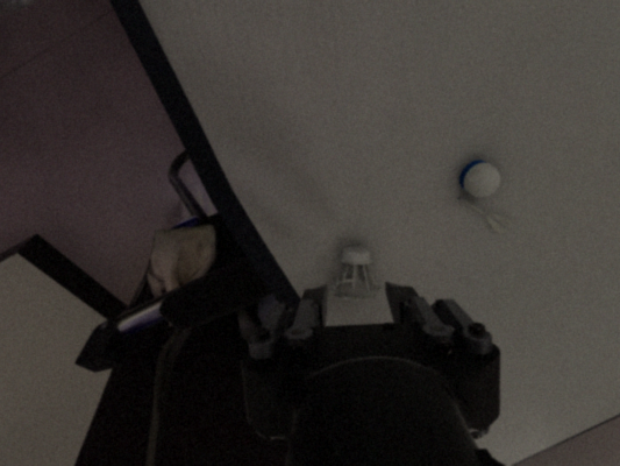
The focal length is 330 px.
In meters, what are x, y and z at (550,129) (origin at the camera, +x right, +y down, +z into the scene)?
(0.194, -0.083, 0.253)

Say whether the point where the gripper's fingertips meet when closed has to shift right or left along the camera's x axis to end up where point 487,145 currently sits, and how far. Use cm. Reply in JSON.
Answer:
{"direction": "right", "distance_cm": 10.7}

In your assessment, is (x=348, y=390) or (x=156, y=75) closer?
(x=348, y=390)

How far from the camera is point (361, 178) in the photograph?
24.9 centimetres

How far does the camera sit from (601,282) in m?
0.367

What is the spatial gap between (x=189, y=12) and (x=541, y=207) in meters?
0.316

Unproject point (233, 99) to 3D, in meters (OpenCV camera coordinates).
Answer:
(-0.047, -0.082, 0.207)

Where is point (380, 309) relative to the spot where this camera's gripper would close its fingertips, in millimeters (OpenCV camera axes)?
(38, 38, 92)

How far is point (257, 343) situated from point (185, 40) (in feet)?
0.556

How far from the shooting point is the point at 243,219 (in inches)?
9.88

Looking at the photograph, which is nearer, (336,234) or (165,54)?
(165,54)

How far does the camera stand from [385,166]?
246 mm

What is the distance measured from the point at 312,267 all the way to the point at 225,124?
13.4 centimetres

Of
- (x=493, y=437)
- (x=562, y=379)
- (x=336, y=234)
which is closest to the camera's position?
(x=336, y=234)

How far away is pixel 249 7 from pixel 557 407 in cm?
68.8

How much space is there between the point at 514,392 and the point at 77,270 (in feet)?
3.785

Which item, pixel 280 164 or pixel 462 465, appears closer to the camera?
pixel 462 465

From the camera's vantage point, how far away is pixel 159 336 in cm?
48.4

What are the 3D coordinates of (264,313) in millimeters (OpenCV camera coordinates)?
(-81, 146, 604)

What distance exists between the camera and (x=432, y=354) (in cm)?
11.3

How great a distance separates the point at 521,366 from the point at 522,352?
0.106ft

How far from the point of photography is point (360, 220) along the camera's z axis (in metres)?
0.268

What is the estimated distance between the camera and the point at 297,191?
246mm

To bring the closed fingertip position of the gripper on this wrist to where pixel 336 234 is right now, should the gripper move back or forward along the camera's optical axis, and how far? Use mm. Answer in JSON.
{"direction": "forward", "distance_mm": 37}

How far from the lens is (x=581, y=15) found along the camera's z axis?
212 millimetres

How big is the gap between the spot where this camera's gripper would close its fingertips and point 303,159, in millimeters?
98

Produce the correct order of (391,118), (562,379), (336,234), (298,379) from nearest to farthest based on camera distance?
(298,379)
(391,118)
(336,234)
(562,379)
